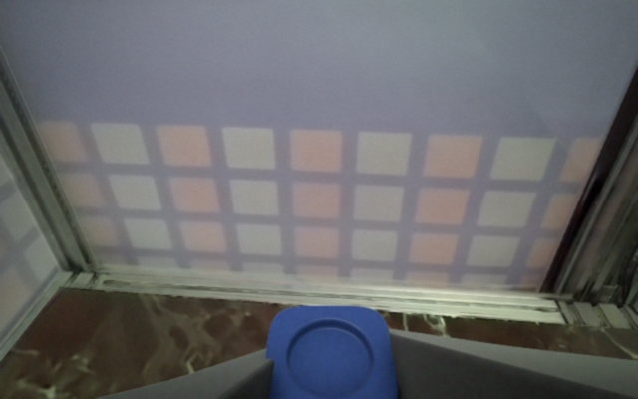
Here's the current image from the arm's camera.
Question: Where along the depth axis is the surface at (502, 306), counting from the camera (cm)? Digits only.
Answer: 51.6

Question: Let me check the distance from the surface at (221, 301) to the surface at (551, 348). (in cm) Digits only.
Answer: 37.1

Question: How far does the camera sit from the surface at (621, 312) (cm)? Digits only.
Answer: 50.4

